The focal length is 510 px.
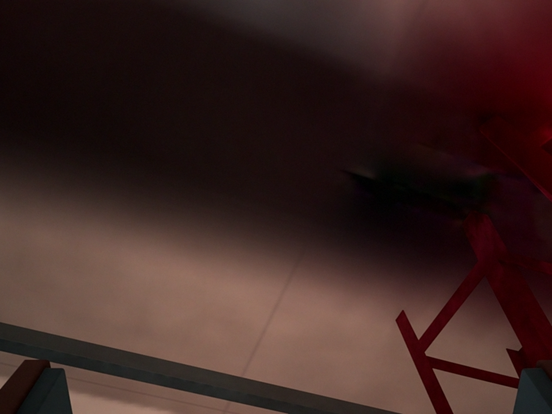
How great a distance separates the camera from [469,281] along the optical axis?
1037 mm

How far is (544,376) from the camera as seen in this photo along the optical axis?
85mm

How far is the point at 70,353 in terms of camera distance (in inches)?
41.16

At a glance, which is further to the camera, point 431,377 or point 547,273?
point 431,377

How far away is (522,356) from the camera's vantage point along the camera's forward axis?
51.61 inches

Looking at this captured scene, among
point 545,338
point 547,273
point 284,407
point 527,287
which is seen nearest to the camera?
point 545,338

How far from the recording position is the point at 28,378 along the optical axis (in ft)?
0.273

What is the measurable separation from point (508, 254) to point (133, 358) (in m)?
0.800

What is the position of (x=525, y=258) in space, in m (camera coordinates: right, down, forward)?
(0.498, 0.102, 1.016)

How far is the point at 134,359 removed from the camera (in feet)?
3.563

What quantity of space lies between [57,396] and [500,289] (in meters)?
0.982

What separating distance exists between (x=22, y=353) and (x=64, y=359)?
84 mm

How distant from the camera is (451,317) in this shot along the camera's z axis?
42.04 inches

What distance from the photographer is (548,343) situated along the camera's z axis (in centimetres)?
82.7

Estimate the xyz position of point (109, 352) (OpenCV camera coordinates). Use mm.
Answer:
(-353, 308, 1078)

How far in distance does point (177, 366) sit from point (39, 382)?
108.8 centimetres

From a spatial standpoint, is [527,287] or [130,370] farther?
[130,370]

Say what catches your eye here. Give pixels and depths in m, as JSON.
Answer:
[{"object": "red stool", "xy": [520, 312], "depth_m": 0.888}]
